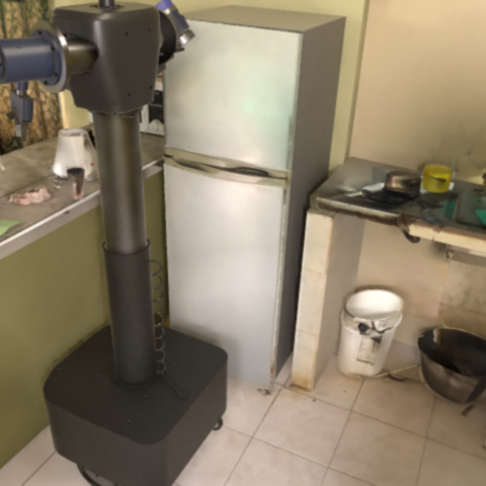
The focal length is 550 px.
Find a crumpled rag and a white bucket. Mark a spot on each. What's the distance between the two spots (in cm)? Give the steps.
Crumpled rag: at (44, 193), depth ≈ 200.7 cm
White bucket: at (362, 308), depth ≈ 281.9 cm
Offset across the image ≈ 141.5 cm
Depth offset = 281.9 - 200.7 = 81.2 cm
Distance = √(offset across the image² + depth offset²) = √(141.5² + 81.2²) = 163.1 cm
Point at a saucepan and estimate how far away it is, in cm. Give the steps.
Pixel: (405, 186)
Opposite edges: (384, 183), (420, 185)
Span in pixels = √((420 - 384)² + (185 - 183)²) = 36 px
Real span ≈ 14.5 cm
Depth = focal length · real span / span in pixels = 550 · 14.5 / 36 = 221.5 cm
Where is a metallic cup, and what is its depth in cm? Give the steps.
Pixel: (79, 173)
Opposite edges: (75, 168), (75, 199)
Span in pixels = 199 - 168 = 31 px
Real span ≈ 11.7 cm
Depth = focal length · real span / span in pixels = 550 · 11.7 / 31 = 207.6 cm
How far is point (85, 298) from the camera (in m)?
2.441
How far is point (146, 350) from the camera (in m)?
2.059
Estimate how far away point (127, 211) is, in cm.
176.6
